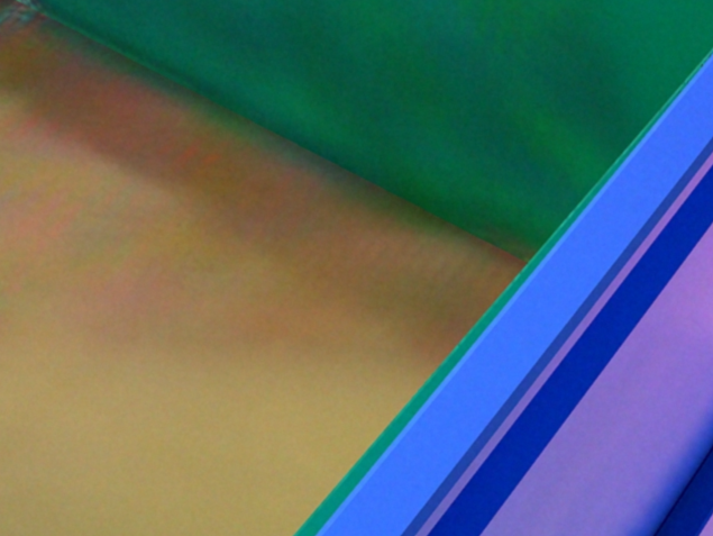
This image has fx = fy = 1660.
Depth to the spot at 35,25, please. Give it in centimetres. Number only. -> 96.6
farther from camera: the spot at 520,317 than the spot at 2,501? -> No
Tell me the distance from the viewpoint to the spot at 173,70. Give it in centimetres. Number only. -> 93.1
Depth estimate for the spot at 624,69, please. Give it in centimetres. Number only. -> 73.7
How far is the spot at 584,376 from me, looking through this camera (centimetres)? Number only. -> 45.1
